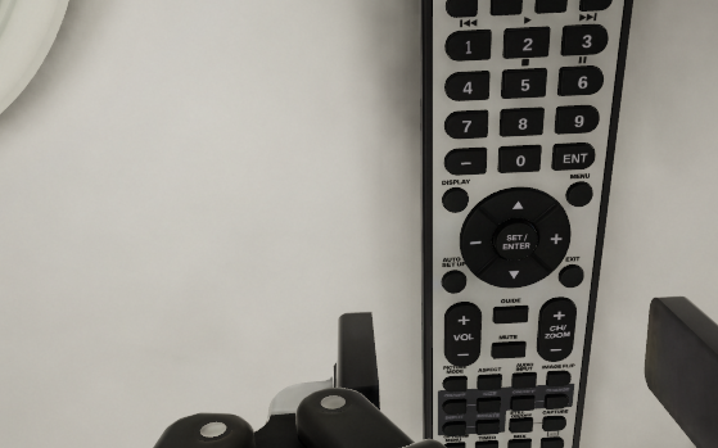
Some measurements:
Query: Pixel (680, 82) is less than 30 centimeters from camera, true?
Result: yes
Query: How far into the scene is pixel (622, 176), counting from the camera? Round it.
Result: 22 centimeters
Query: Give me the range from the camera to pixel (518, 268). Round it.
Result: 21 centimeters
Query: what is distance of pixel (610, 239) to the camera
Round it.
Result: 23 centimeters
